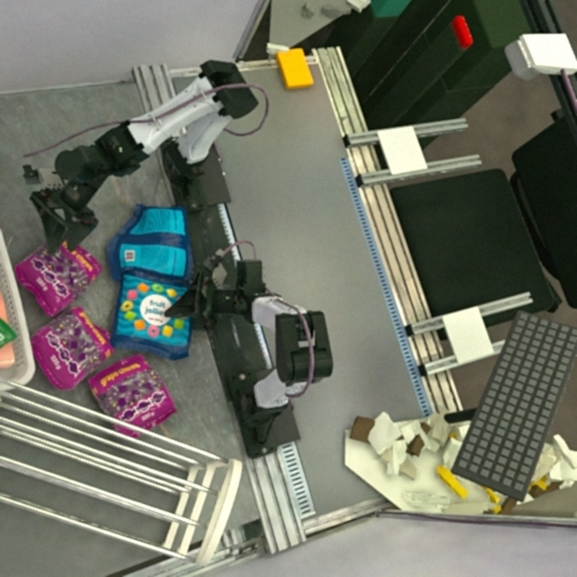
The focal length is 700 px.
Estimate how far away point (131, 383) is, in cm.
148.7
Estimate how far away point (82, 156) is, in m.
1.288
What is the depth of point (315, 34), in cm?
294.5
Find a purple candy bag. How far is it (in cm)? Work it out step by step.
Pixel: (72, 359)
Endpoints: (42, 369), (96, 326)
Span in the image = √((96 - 42)² + (369 - 326)²) = 69 px
True span ≈ 15.2 cm
Distance from the camera = focal length · true span / span in the image = 700 · 15.2 / 69 = 154.2 cm
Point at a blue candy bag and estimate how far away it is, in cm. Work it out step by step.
Pixel: (135, 324)
Endpoints: (115, 308), (191, 321)
Span in the image = √((191 - 115)² + (321 - 308)²) = 77 px
True span ≈ 17.4 cm
Distance from the camera = focal length · true span / span in the image = 700 · 17.4 / 77 = 158.2 cm
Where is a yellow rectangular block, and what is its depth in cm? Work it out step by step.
Pixel: (297, 63)
Endpoints: (288, 51), (300, 87)
Span in the image = √((300 - 288)² + (87 - 51)²) = 38 px
True span ≈ 10.6 cm
Distance from the camera = focal length · true span / span in the image = 700 · 10.6 / 38 = 195.3 cm
